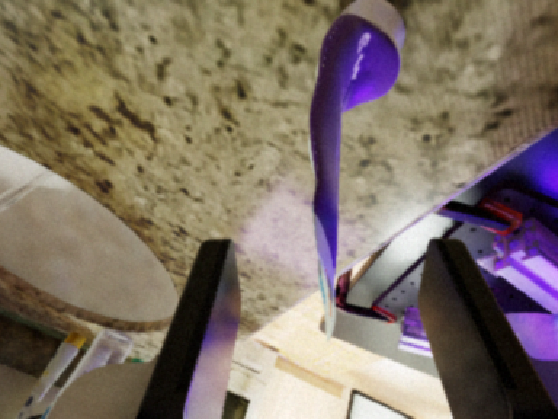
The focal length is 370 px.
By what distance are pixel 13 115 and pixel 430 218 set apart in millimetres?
379

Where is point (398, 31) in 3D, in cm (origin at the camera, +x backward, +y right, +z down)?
(-15.3, 5.0, -7.5)

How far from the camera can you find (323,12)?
0.164 meters

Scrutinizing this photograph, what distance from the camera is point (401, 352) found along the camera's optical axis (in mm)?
644

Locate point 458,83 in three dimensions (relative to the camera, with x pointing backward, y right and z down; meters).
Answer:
(-0.165, 0.083, -0.058)

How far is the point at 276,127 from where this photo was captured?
0.219 meters

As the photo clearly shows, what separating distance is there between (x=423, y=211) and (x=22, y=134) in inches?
12.15

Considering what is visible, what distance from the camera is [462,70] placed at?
160mm

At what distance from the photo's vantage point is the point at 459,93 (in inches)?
6.62

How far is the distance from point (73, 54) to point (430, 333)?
0.811ft

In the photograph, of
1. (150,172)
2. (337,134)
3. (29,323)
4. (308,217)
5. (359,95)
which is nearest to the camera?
(337,134)

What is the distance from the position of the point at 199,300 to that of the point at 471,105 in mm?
163

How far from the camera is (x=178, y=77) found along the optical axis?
0.713ft

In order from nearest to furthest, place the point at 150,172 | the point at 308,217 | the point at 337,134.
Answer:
the point at 337,134, the point at 308,217, the point at 150,172

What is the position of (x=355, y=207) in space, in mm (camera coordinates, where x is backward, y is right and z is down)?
(-247, 51, -1)

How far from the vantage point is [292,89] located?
19.7 cm

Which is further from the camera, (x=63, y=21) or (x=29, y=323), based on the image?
(x=29, y=323)

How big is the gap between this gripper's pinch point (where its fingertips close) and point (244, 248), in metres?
0.250

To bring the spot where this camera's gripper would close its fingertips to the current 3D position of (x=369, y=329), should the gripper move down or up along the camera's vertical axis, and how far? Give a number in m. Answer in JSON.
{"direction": "down", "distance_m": 0.188}

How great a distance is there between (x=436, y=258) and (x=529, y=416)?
32 millimetres

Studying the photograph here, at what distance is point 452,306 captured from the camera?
6.3 centimetres

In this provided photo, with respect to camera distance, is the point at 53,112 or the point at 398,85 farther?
the point at 53,112

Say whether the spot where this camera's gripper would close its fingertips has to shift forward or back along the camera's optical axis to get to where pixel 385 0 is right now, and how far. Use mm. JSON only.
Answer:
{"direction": "forward", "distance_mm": 68}

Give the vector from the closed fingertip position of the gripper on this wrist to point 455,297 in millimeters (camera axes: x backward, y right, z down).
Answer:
(22, 19, 2)

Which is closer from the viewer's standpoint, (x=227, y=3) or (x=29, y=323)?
(x=227, y=3)

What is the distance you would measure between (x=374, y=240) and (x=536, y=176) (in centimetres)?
17.0

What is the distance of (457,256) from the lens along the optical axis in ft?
0.222
